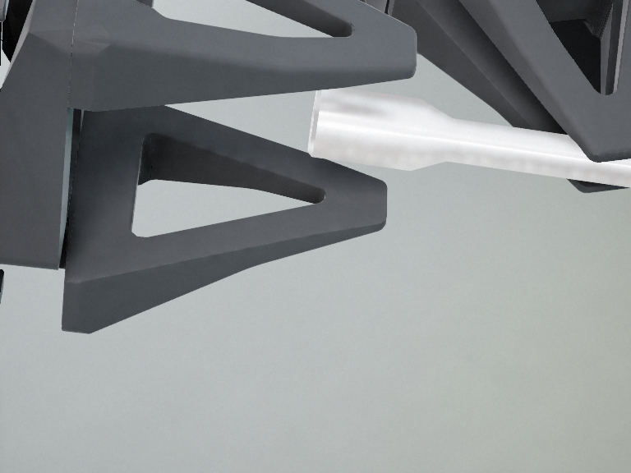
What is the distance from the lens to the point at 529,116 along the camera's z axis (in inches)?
21.46

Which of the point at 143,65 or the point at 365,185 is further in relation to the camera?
the point at 365,185

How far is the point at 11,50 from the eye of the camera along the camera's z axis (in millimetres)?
558

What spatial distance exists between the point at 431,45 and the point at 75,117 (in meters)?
0.090

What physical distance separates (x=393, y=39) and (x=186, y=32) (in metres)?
0.051

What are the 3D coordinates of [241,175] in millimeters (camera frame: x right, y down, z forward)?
(-18, -15, 554)

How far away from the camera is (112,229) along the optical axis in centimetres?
53.1

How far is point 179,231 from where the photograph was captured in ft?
1.746

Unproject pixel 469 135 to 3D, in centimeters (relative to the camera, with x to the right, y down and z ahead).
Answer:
(3.5, -2.3, 52.7)

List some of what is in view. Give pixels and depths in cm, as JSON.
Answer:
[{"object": "long silver extension bar", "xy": [364, 123], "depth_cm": 52.2}]

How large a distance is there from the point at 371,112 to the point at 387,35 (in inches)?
0.80

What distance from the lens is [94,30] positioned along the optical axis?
18.58 inches

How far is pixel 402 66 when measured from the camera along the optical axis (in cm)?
50.6

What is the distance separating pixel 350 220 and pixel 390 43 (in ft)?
0.162

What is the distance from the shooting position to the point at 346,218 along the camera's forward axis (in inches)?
21.24

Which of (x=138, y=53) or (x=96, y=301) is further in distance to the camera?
(x=96, y=301)

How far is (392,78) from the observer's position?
507 millimetres

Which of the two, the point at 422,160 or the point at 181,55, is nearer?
the point at 181,55
